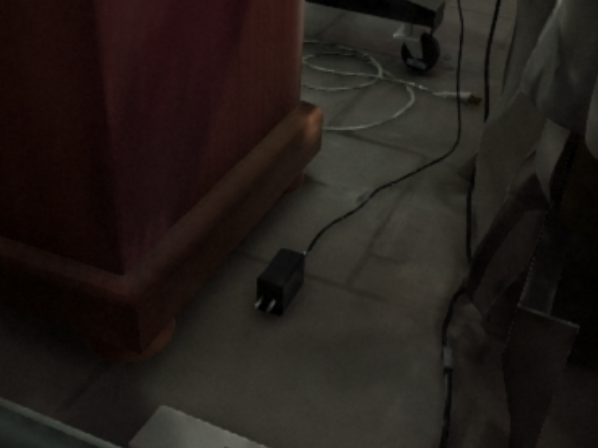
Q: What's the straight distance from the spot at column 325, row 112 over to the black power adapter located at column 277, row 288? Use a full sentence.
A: From the spot at column 325, row 112 to the black power adapter located at column 277, row 288 it is 44.4 centimetres.
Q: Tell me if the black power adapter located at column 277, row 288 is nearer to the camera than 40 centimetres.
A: no
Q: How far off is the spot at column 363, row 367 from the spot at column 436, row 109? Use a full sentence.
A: From the spot at column 436, row 109 to the spot at column 363, row 367 it is 55.1 centimetres.
